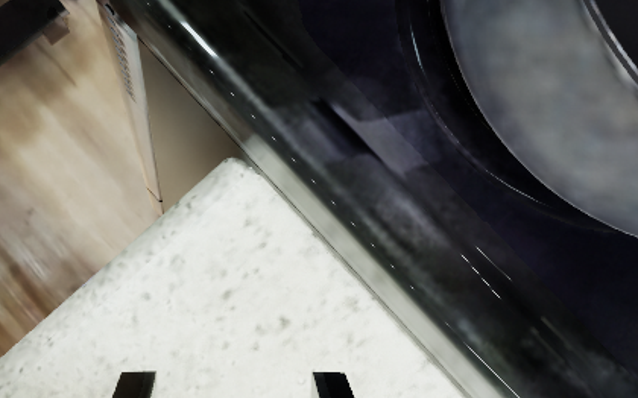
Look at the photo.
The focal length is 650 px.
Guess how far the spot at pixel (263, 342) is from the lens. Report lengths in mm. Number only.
285
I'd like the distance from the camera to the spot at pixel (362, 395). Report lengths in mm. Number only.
291
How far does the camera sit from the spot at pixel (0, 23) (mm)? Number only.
1036
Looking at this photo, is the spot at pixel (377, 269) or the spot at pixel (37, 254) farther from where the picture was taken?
spot at pixel (37, 254)
